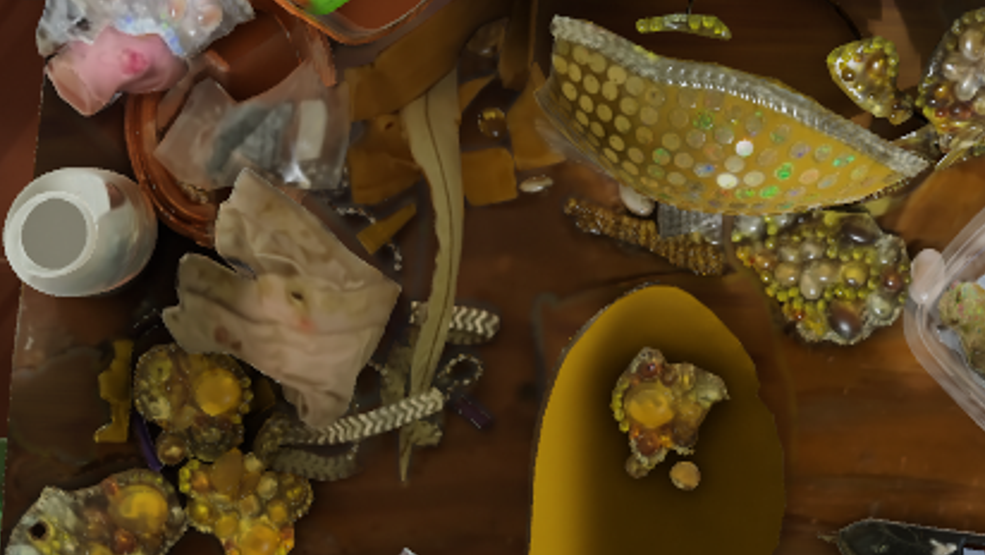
Can the hand, opened 10 cm, get around the white bottle near (113, 221)?
(A) Yes
(B) No
-> A
How far are the beige rag near (283, 319) and the white bottle near (113, 221) from each other?
(A) 6 cm
(B) 12 cm
-> B
